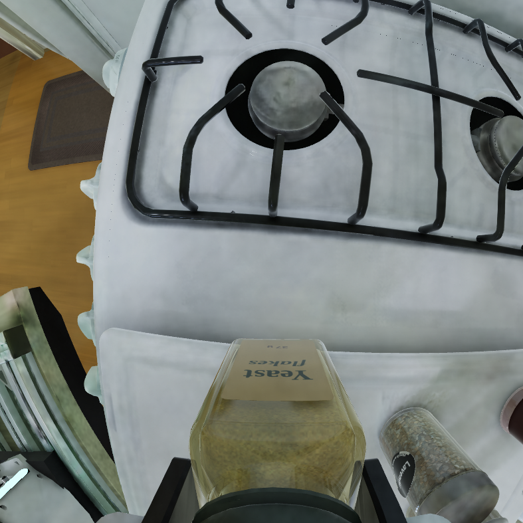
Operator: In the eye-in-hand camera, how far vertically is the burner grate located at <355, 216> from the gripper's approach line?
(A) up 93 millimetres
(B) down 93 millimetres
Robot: (A) up 93 millimetres
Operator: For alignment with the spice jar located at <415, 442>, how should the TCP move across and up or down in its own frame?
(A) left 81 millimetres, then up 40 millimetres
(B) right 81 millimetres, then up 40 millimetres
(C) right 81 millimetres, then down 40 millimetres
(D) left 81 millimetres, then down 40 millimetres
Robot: (C) right 81 millimetres, then down 40 millimetres
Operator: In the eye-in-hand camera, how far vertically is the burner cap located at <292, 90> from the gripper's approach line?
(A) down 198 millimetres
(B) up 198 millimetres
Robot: (B) up 198 millimetres
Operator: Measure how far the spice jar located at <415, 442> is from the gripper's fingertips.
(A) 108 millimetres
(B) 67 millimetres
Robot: (A) 108 millimetres
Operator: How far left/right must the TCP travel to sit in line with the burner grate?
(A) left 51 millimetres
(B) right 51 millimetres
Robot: (B) right 51 millimetres
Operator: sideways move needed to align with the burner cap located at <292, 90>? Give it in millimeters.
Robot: right 12 millimetres
